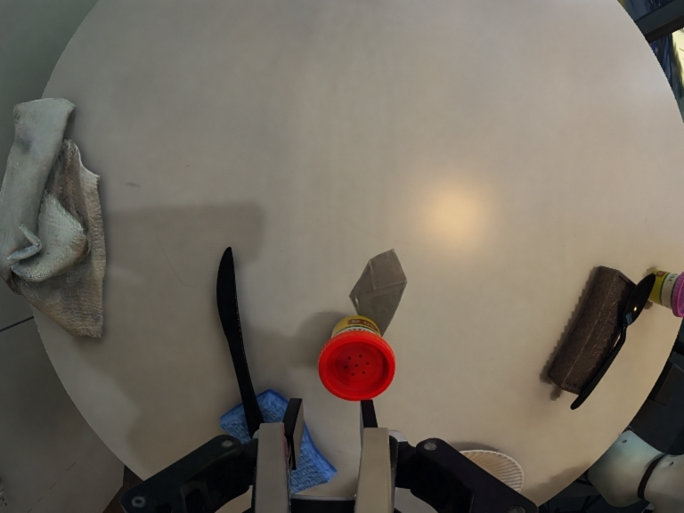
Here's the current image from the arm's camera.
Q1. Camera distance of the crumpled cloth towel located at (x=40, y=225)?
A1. Approx. 19.1 cm.

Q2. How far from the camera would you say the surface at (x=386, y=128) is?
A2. Approx. 22.4 cm.

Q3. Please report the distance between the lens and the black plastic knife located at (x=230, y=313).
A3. Approx. 23.6 cm.

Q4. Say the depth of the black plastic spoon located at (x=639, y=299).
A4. Approx. 20.7 cm.

